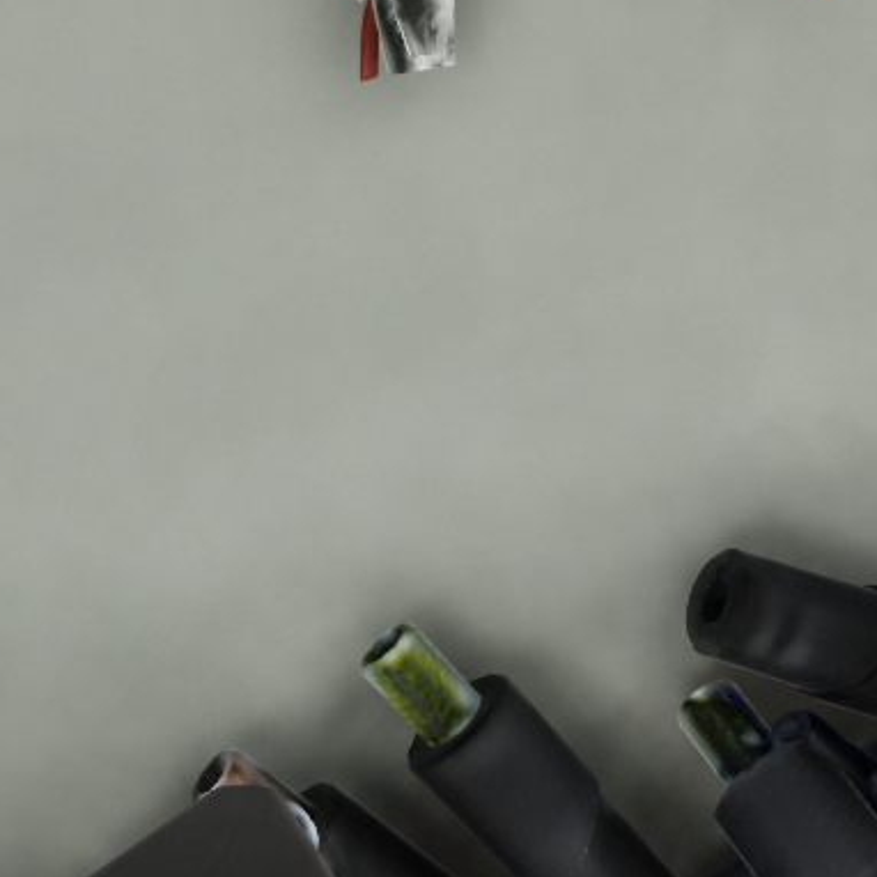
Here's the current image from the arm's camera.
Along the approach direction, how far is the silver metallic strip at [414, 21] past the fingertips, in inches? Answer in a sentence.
The along-axis distance from the fingertips to the silver metallic strip at [414, 21] works out to 3.6 in.
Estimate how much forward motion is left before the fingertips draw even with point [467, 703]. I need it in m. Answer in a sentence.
Moving straight along its axis, the tool tip reaches the level of point [467, 703] after 0.104 m.
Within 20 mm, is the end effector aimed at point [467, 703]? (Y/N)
N.
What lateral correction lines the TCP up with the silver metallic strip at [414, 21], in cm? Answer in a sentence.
The left-right offset of the silver metallic strip at [414, 21] with respect to the end effector is 1.3 cm right.
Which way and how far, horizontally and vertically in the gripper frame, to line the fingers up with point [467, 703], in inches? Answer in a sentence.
The alignment correction needed for point [467, 703] in the tool frame is 0.8 in right and 1.7 in down.
